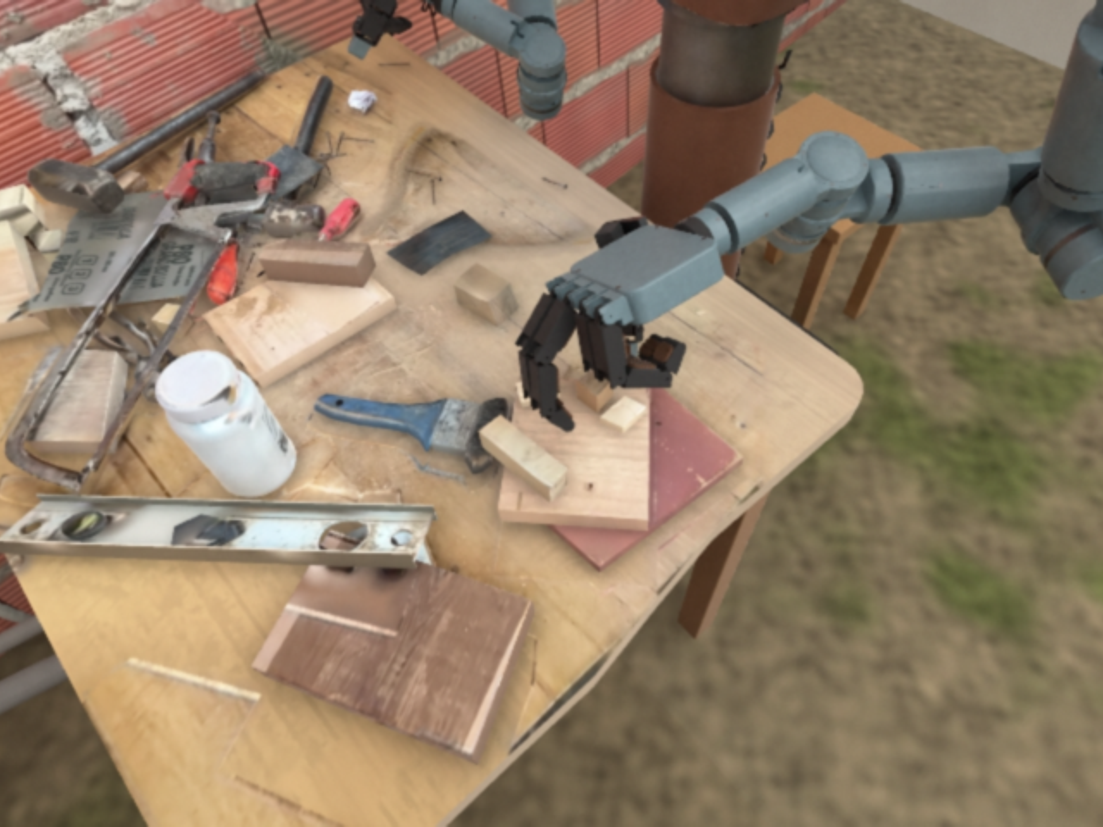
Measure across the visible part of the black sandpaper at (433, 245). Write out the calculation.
Physical size ≈ 11.1 cm
Edges: (401, 264), (476, 222)
Size in pixels = √((476 - 401)² + (264 - 222)²) = 86 px
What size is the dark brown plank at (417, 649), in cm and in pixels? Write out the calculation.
Physical size ≈ 19.4 cm
Edges: (288, 601), (508, 683)
Size in pixels = √((508 - 288)² + (683 - 601)²) = 235 px
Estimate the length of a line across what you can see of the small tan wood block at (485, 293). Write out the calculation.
Physical size ≈ 7.3 cm
Edges: (458, 277), (515, 311)
Size in pixels = √((515 - 458)² + (311 - 277)²) = 66 px
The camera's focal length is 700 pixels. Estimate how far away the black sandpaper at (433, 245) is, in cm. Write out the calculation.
Distance = focal length × physical size / size in pixels = 700 × 11.1 / 86 = 90.3 cm
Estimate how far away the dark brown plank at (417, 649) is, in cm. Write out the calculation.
Distance = focal length × physical size / size in pixels = 700 × 19.4 / 235 = 57.8 cm
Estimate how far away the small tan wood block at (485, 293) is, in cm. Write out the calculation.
Distance = focal length × physical size / size in pixels = 700 × 7.3 / 66 = 77.4 cm
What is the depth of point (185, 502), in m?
0.643
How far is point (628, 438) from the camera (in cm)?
65.8
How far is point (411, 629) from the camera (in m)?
0.559
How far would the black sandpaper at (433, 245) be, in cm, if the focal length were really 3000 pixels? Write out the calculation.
Distance = focal length × physical size / size in pixels = 3000 × 11.1 / 86 = 387.2 cm
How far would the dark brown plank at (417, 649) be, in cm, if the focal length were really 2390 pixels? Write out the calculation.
Distance = focal length × physical size / size in pixels = 2390 × 19.4 / 235 = 197.3 cm
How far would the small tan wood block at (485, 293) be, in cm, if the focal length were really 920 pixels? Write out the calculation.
Distance = focal length × physical size / size in pixels = 920 × 7.3 / 66 = 101.8 cm
